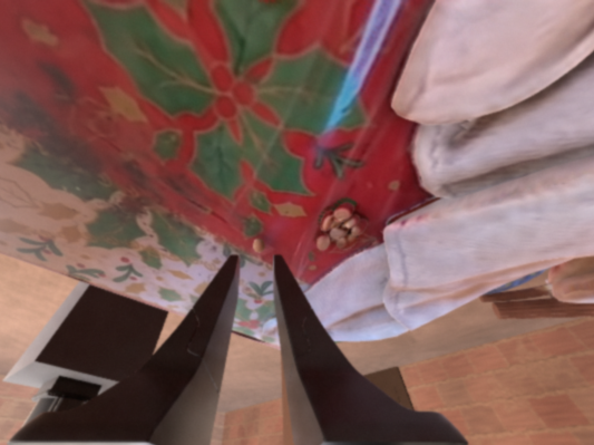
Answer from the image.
Query: I'm aiming for the point at (408,65): left or right from here?
Result: Right
Query: How much do the fingers need to go left or right to get in line with the point at (428,17)?
Result: 0.050 metres right
Query: how far till the fingertips are even with the point at (371,290)
Result: 0.009 metres
Query: lateral delta fingertips to the point at (371,290)
Result: 0.074 metres right
Query: How far in front of the tool tip does the point at (408,65) sit along the gripper's axis, ignoring sideways offset?
Result: 0.006 metres
